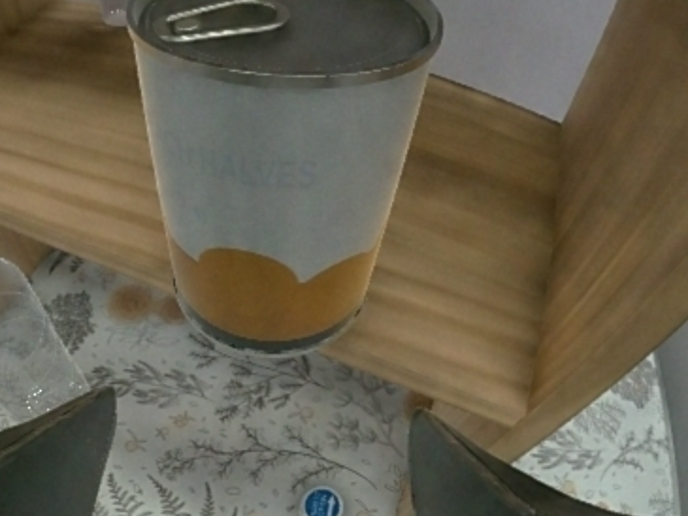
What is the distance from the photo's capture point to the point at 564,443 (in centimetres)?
40.5

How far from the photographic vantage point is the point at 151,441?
35.8 centimetres

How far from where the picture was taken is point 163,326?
41.9 centimetres

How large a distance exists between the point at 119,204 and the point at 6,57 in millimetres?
180

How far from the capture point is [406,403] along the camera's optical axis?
408 mm

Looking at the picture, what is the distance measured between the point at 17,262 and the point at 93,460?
362 millimetres

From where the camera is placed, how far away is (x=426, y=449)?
131 millimetres

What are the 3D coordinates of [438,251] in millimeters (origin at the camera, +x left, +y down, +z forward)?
(-39, -3, 222)

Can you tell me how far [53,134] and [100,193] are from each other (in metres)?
0.06

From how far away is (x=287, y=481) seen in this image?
35.6 centimetres

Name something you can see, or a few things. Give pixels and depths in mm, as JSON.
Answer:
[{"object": "tin can", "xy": [281, 238], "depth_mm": 133}]

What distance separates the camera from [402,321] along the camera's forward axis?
0.20 meters

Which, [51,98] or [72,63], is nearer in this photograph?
[51,98]

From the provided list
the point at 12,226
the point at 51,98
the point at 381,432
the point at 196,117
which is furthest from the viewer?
the point at 381,432

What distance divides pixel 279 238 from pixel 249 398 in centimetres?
28.8

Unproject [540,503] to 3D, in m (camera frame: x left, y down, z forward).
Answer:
(-0.036, 0.042, 0.084)

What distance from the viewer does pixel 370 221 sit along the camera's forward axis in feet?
0.47

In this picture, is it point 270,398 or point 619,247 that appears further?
point 270,398
